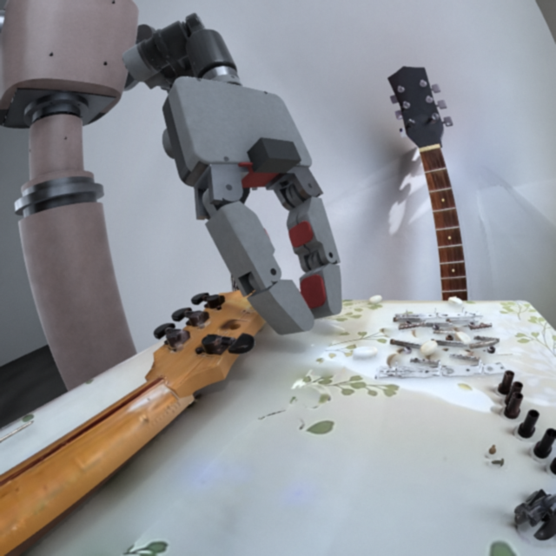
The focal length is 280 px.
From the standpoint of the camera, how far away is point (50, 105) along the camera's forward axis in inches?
10.78

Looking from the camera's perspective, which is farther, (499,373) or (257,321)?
(257,321)

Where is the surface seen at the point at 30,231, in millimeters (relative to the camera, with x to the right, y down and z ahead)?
(-354, -67, 284)

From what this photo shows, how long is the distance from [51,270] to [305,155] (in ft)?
1.226

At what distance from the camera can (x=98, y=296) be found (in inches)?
14.14

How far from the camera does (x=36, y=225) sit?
0.285 m

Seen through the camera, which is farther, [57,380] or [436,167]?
[57,380]

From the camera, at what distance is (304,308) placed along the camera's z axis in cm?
23.2

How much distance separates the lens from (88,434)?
4.53 inches

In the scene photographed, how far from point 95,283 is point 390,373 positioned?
1.308ft

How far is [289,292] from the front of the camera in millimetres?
227

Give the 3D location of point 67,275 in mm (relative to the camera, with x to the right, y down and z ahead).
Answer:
(-300, -3, 318)

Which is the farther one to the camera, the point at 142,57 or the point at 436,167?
the point at 436,167

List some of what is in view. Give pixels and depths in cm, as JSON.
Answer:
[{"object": "wooden guitar", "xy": [208, 357], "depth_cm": 19.9}, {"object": "silver tuner plate", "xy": [440, 373], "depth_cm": 16.9}, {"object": "black bushing", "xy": [525, 428], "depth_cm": 9.4}]

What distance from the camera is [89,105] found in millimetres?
348

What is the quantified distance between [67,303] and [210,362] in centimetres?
28.7

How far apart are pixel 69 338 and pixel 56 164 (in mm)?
264

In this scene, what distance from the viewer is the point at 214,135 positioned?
21.6 cm
